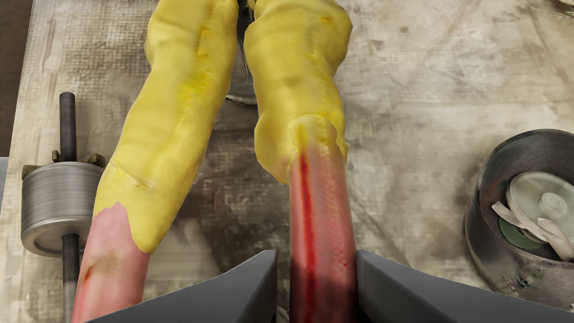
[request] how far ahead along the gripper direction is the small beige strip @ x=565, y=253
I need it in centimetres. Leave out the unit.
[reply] 12.7
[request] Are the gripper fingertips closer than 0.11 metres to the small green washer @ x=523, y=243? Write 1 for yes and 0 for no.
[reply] 0
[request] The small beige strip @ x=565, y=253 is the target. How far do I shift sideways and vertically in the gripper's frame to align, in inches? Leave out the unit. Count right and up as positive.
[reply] (4.9, -2.5)
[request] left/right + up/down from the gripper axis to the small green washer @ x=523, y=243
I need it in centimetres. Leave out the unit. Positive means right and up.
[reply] (11.3, -6.7)
